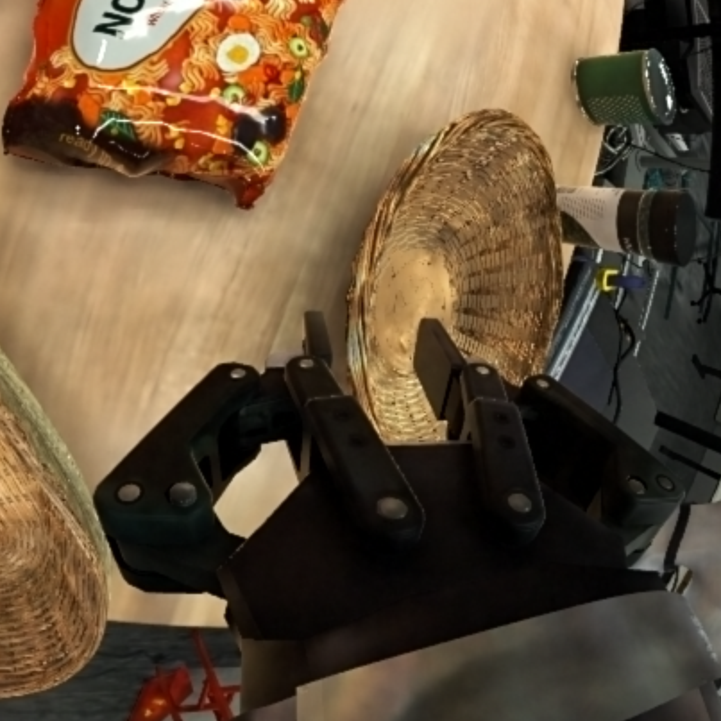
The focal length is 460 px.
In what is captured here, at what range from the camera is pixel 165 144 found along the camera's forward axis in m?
0.156

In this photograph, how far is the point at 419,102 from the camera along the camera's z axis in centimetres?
25.7

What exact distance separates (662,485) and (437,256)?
0.223 meters

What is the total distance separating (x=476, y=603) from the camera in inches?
1.70

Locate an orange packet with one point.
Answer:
[226, 59]

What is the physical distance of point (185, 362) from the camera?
0.225 meters

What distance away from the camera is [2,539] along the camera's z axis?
17.0 cm

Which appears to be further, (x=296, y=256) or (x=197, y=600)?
(x=197, y=600)

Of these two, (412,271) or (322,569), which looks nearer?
(322,569)

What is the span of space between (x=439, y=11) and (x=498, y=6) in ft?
0.224

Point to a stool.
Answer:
(224, 709)

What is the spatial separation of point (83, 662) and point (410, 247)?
0.293m

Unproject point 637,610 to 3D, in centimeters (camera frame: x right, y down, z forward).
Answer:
(3.0, 2.5, 3.7)

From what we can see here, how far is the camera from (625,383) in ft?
2.448

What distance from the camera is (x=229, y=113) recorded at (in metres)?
0.162

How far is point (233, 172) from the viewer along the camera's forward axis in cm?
18.2

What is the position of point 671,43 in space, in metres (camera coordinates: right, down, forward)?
(1.058, -1.031, 1.014)

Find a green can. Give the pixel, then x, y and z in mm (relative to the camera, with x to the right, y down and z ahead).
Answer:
(605, 81), at (213, -233, 300)

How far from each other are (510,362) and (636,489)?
22.6 cm

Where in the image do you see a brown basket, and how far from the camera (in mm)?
[394,339], 285 mm

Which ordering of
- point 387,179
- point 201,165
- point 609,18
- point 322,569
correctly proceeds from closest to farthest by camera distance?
point 322,569
point 201,165
point 387,179
point 609,18
